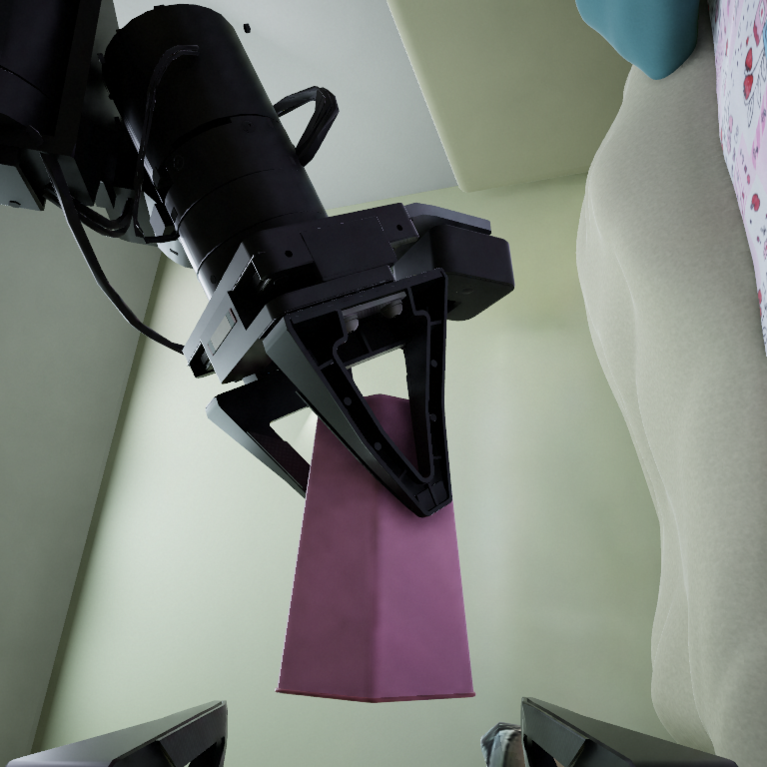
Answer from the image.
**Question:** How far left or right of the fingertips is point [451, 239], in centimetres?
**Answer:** Right: 3.1 cm

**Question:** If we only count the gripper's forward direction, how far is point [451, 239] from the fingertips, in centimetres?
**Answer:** Approx. 5.6 cm

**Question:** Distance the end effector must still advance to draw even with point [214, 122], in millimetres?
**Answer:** Approx. 23 mm

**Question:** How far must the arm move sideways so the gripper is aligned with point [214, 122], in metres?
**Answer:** Left: 0.058 m

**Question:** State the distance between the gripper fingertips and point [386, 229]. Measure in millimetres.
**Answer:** Approx. 160 mm

